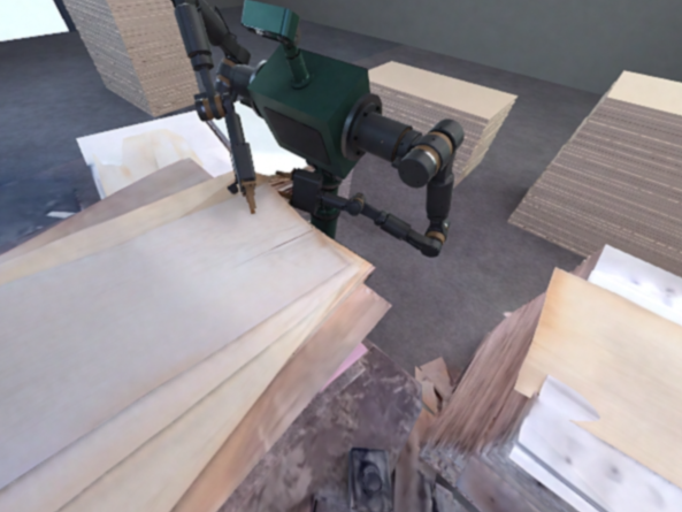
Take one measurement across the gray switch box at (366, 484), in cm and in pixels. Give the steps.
Physical span: about 7.6 cm
Opposite edges: (348, 484), (391, 484)
Span in the image = 391 - 348 = 43 px
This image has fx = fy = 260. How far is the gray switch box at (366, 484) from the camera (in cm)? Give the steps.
Distance from the camera = focal length * physical span / span in the image = 260 * 7.6 / 43 = 46.0 cm
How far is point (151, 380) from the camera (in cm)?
53.4
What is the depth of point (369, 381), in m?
0.636
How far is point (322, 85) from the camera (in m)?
0.703
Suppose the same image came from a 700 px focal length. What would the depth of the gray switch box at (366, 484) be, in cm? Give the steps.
Distance from the camera = focal length * physical span / span in the image = 700 * 7.6 / 43 = 123.7 cm
